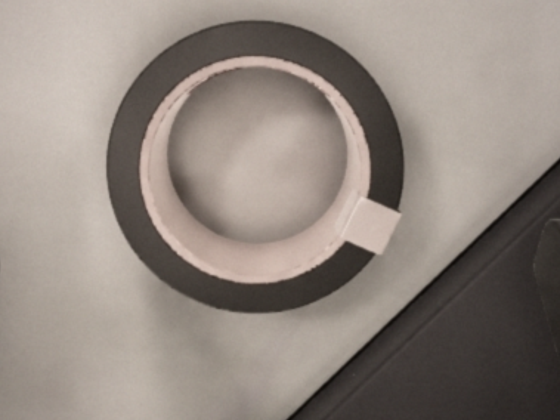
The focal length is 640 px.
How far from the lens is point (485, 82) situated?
13.2 cm

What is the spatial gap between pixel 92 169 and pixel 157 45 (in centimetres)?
3.0

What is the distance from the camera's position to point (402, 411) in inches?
5.49

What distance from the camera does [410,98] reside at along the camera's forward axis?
0.436ft

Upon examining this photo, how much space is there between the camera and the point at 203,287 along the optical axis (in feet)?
0.40

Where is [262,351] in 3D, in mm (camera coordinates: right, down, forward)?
(-4, 31, 146)

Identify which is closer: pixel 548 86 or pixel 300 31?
pixel 300 31

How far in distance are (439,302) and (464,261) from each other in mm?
11

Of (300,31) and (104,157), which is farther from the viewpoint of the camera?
(104,157)

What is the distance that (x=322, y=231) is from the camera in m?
0.13

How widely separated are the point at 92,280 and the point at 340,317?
55 mm

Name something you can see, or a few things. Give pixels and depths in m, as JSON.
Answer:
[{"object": "black tape roll", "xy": [194, 56], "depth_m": 0.110}]

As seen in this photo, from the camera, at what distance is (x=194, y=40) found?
11.0 cm

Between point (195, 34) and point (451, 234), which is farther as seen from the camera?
point (451, 234)

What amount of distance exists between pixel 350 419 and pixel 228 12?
89 millimetres

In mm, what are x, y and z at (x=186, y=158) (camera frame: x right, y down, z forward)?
(-20, -11, 135)

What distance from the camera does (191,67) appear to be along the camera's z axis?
0.11 metres

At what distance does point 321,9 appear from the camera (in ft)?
0.42
